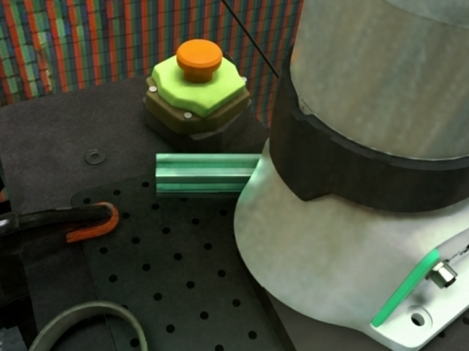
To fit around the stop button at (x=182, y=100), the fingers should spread 4.0 inches.
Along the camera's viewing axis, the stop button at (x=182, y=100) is 16.8 inches out.
